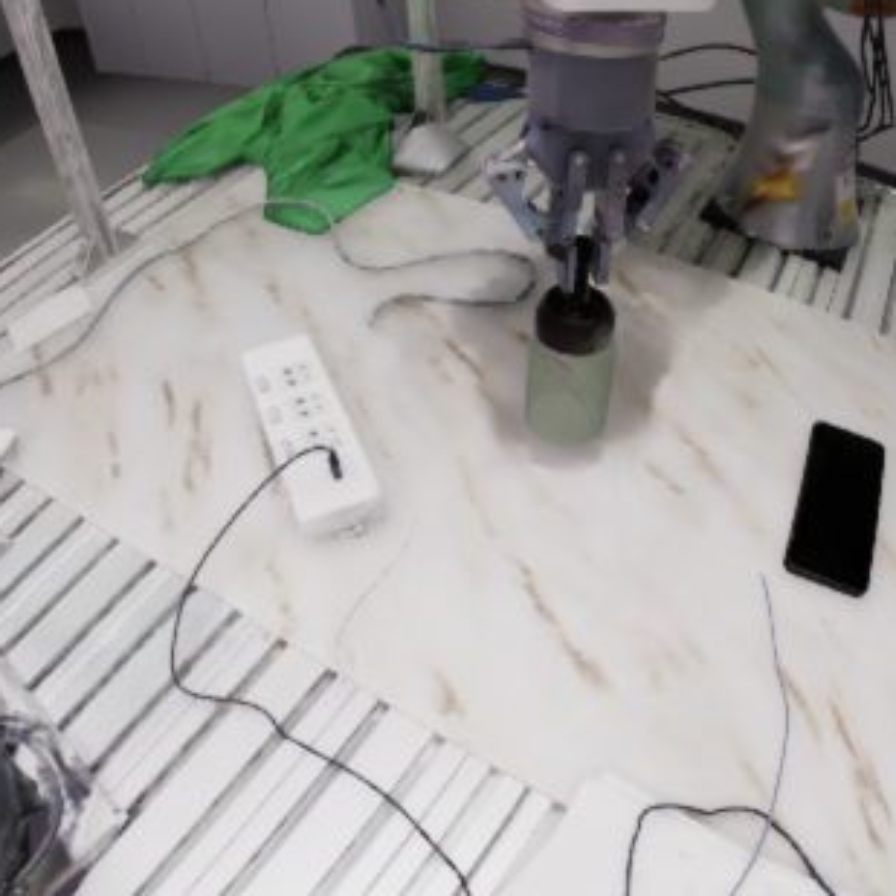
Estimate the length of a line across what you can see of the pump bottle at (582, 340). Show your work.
Physical span ≈ 6.4 cm
Endpoints: (528, 337), (617, 343)
Span in pixels = sqrt((617 - 528)^2 + (343 - 337)^2) = 89 px
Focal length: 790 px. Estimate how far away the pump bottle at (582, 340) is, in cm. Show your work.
Distance = focal length * physical span / span in pixels = 790 * 6.4 / 89 = 56.8 cm
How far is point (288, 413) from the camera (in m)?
0.66
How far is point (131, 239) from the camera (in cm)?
94.5
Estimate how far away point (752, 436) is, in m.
0.63
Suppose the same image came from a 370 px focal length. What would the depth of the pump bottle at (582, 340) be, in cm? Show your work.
Distance = focal length * physical span / span in pixels = 370 * 6.4 / 89 = 26.6 cm
